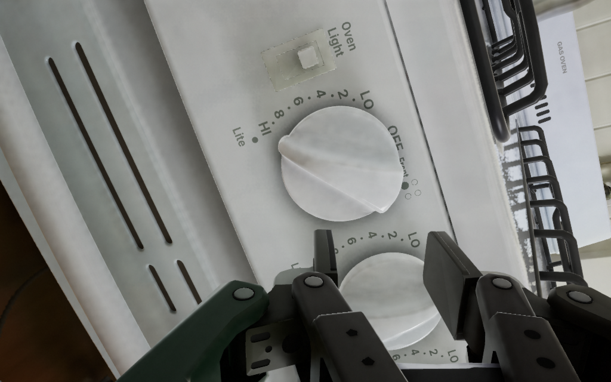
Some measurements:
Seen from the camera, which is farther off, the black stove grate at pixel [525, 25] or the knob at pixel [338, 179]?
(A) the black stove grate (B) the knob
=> A
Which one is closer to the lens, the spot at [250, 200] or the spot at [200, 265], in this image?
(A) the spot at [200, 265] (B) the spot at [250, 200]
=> B
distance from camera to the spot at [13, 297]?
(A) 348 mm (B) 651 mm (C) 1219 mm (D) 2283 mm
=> A
